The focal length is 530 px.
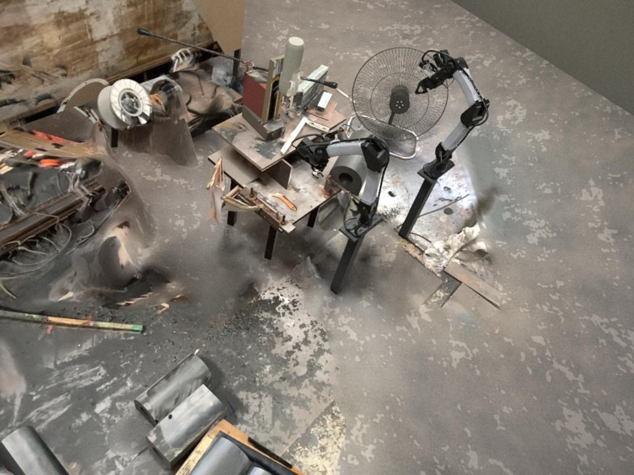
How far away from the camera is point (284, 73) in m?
2.140

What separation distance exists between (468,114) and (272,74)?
0.921 metres

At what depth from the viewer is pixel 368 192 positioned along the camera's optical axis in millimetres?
2281

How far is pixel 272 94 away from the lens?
91.57 inches

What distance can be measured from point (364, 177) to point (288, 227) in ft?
1.523

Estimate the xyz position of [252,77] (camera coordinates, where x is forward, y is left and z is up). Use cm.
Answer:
(233.5, 28.2, 70.3)

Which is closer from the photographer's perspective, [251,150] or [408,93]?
[251,150]

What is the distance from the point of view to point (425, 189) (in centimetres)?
289.1

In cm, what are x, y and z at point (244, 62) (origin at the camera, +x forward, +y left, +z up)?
(231.9, 31.5, 76.4)

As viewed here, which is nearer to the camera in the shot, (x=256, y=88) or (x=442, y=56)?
(x=256, y=88)

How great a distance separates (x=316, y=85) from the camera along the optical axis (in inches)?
103.67

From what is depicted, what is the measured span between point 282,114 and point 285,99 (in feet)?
1.096

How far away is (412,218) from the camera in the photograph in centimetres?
306.8

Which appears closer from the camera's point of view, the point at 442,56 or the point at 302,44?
the point at 302,44

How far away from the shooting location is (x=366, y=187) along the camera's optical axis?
2273 mm

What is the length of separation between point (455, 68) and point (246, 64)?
0.955m

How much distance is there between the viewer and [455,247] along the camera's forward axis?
3.185 metres
